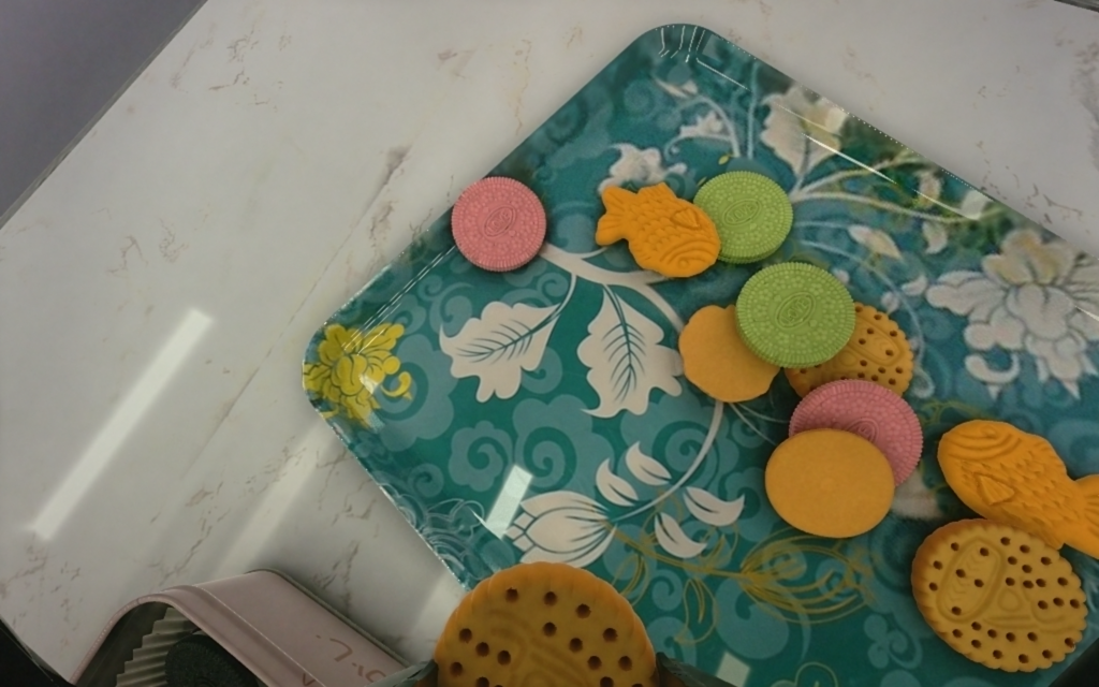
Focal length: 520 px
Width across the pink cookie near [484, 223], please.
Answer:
4.4cm
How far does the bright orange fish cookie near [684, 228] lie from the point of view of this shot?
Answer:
22.7cm
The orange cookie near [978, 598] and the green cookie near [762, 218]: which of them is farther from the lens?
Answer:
the green cookie
